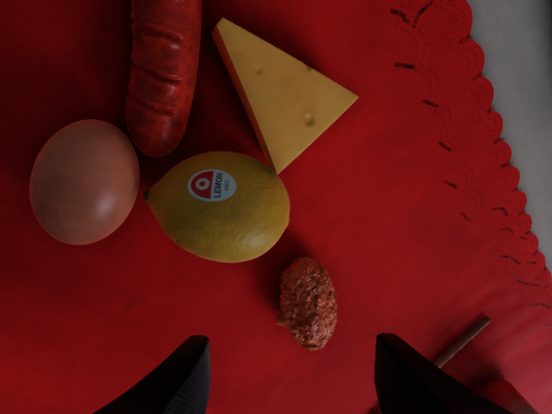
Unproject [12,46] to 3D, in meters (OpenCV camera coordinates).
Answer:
(-0.110, -0.067, 0.144)

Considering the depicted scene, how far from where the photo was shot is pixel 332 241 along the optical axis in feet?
0.734

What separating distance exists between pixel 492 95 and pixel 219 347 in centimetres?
24.0

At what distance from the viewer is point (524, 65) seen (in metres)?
0.208

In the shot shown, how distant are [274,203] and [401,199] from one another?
10.8 centimetres

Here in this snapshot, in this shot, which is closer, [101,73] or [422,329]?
[101,73]

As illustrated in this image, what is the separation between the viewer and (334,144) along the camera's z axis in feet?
0.645

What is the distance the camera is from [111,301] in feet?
0.672

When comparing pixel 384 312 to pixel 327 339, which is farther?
pixel 384 312

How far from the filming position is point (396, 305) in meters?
0.263

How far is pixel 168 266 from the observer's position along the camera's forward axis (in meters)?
0.204

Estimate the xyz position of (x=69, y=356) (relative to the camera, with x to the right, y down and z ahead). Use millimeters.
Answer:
(-129, 93, 213)

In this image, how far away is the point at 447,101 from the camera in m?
0.202

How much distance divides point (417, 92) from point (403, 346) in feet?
0.480

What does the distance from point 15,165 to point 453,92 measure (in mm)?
237

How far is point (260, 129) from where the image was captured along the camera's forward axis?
152 mm

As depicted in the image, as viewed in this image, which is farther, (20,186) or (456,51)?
(456,51)
